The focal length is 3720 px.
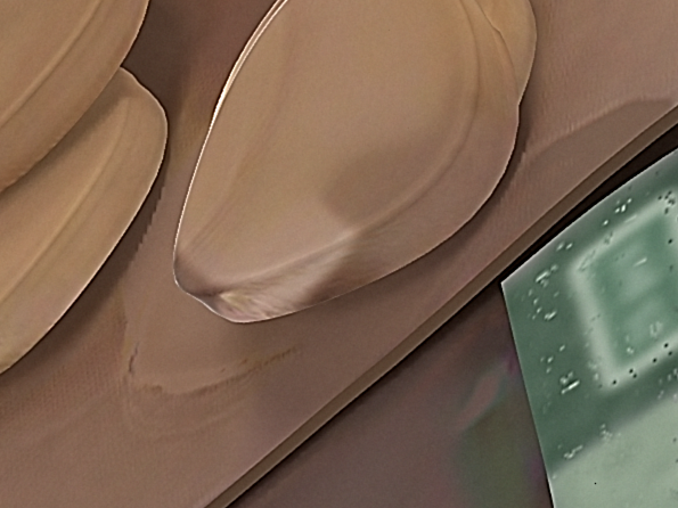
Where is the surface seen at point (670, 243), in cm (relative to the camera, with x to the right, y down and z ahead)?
(6.3, -0.2, 70.8)

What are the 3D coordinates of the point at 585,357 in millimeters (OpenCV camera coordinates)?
(47, 20, 706)

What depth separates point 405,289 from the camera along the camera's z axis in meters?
0.764

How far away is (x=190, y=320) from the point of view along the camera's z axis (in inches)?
32.25

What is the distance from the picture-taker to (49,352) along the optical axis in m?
0.855

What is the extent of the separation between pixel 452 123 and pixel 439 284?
0.109ft

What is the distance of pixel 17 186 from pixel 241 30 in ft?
0.209

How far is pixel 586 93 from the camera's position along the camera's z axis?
75.0cm

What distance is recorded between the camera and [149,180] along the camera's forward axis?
2.806 feet

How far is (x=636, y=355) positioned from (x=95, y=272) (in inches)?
7.29

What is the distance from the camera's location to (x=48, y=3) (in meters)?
0.872

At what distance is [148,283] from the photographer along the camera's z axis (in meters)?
0.840

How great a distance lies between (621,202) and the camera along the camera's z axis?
2.374 ft

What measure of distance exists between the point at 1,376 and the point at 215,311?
108 millimetres

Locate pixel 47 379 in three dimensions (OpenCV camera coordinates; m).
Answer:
(-0.066, 0.029, 0.849)

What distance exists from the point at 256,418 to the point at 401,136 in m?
0.071

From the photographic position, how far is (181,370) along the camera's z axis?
0.811 meters
